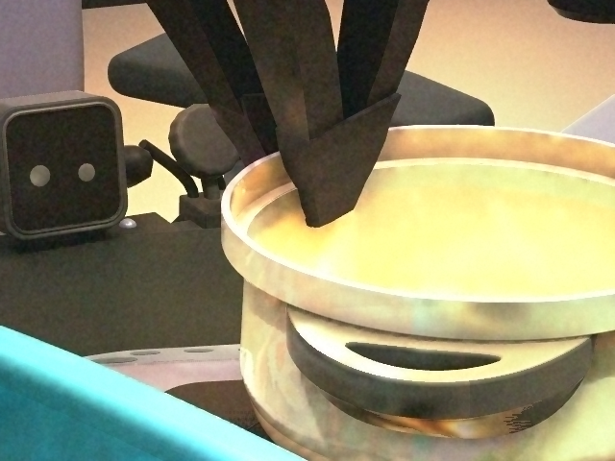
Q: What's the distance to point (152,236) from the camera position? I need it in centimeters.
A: 70.8 centimetres.
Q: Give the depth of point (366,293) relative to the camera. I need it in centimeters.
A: 40.4 centimetres.
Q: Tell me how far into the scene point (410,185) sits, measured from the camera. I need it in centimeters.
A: 50.3 centimetres.
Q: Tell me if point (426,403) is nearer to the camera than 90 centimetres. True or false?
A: True.
